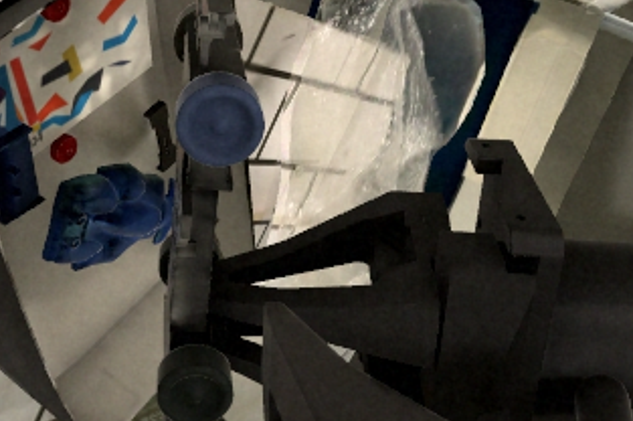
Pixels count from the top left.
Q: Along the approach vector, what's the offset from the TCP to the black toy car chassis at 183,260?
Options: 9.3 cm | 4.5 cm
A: 9.3 cm
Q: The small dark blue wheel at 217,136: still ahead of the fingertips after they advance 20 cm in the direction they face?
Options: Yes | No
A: No
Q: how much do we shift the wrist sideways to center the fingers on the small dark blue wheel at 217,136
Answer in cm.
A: Right by 1.5 cm.
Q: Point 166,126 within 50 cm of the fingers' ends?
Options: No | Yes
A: Yes
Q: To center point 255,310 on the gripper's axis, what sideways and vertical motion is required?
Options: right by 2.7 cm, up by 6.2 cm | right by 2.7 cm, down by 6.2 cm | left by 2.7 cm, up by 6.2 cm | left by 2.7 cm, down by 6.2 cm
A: right by 2.7 cm, down by 6.2 cm
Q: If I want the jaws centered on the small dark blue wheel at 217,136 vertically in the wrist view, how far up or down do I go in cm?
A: Up by 0.2 cm.
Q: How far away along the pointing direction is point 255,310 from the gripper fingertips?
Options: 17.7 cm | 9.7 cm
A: 9.7 cm
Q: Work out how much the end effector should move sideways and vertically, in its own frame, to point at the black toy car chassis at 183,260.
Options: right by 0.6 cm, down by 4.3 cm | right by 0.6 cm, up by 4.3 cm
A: right by 0.6 cm, down by 4.3 cm
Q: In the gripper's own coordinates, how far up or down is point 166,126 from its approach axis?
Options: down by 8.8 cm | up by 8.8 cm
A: down by 8.8 cm
